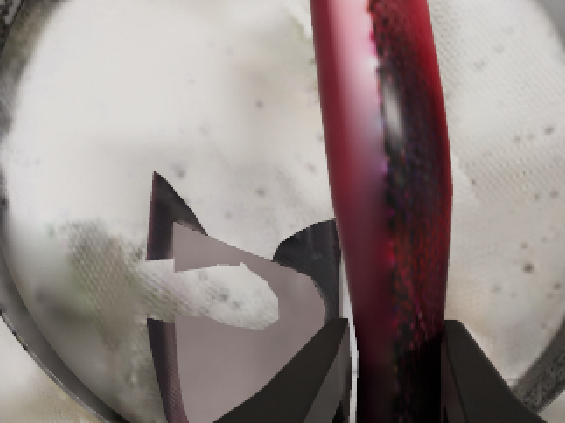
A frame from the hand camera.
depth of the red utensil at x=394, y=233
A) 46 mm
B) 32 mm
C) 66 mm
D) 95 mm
D
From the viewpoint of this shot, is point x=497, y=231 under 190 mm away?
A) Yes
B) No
B
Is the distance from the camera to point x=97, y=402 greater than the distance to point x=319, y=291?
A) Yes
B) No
A
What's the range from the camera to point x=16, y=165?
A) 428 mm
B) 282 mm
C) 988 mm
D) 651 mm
B
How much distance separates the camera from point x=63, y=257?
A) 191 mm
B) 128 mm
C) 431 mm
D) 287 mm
D
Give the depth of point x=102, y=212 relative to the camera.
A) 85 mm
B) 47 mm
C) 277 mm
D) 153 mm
C
